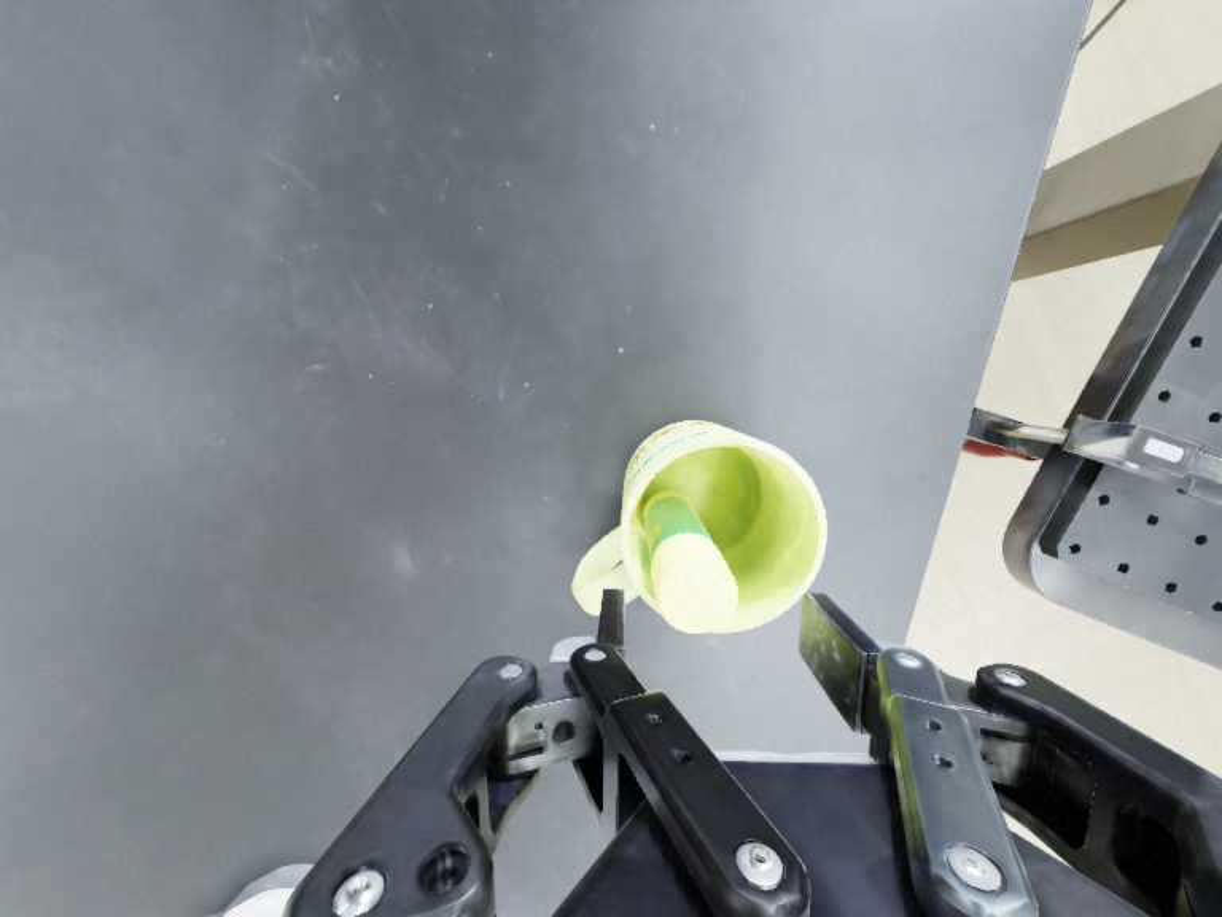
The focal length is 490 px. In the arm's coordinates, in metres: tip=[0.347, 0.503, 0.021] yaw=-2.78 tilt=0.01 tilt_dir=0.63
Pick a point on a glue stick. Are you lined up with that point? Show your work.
Glue stick: pixel (678, 515)
Spot straight below the gripper: (700, 590)
Gap right in the image ≈ -0.002 m
Gap up in the image ≈ 0.012 m
Image right, in the arm's axes = (cos(yaw), sin(yaw)) = (cos(-2.78), sin(-2.78)) = (-0.935, -0.354)
Image up, in the arm's axes = (-sin(yaw), cos(yaw)) = (0.354, -0.935)
Move = gap right · image right + gap up · image up = -0.002 · (-0.935, -0.354) + 0.012 · (0.354, -0.935) = (0.006, -0.011) m
New position = tip + move = (0.347, 0.503) + (0.006, -0.011) = (0.353, 0.492) m
Length of the move = √(0.006² + (-0.011)²) = 0.013 m
Lined up (within 0.02 m)? 0.013 < 0.02, so yes
